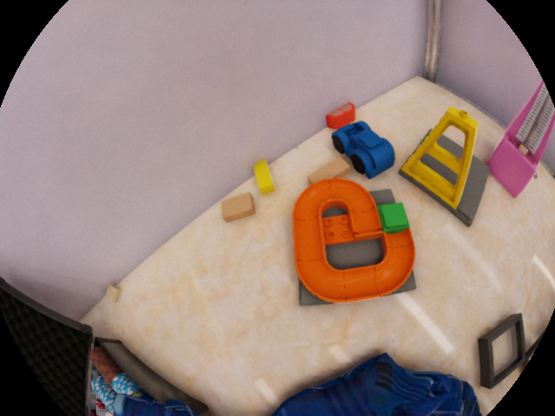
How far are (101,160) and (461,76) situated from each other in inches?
28.55

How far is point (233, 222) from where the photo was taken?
28.2cm

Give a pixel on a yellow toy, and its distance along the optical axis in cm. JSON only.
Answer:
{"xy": [460, 119], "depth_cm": 11.9}

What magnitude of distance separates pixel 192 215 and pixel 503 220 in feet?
1.574

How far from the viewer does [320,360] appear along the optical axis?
0.168 m

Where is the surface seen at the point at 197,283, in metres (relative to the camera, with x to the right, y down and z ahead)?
(-0.109, 0.103, 0.248)

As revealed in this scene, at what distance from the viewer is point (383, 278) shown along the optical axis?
17.6 cm

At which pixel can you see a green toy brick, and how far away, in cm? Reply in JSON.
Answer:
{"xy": [399, 221], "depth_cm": 18.6}

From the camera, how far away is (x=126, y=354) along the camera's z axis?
194 mm

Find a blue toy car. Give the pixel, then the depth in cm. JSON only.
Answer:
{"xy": [379, 155], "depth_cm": 23.3}

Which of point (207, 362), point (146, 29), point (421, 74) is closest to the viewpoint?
point (146, 29)

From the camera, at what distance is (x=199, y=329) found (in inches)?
8.44

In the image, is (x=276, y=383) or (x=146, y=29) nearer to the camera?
(x=146, y=29)

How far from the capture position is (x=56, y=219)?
0.492 ft

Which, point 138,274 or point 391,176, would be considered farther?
point 138,274

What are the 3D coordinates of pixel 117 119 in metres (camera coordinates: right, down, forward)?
(-0.162, -0.090, 0.147)

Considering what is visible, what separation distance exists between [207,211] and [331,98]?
0.887 ft

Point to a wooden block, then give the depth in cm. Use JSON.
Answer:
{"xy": [238, 209], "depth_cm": 26.9}

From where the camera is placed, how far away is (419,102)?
1.022ft

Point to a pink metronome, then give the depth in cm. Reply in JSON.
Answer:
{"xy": [498, 163], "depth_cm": 17.6}

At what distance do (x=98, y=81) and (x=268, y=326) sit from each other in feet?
1.015

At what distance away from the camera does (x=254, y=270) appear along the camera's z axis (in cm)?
23.8
